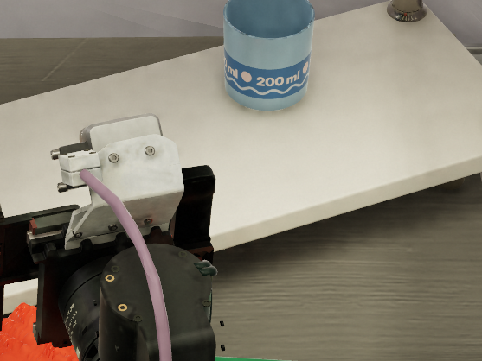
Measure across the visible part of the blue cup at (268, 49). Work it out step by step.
Real size ≈ 6.4 cm
Edges: (224, 49), (311, 49)
Apparent size = 311 - 224 = 87 px
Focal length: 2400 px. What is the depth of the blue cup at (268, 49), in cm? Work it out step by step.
Distance from the camera = focal length · real size / apparent size = 2400 · 6.4 / 87 = 176.6 cm
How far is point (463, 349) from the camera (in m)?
1.678
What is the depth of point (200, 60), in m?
1.826
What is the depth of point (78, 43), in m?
1.954
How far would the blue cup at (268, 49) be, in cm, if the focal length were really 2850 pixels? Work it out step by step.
Distance from the camera = focal length · real size / apparent size = 2850 · 6.4 / 87 = 209.7 cm
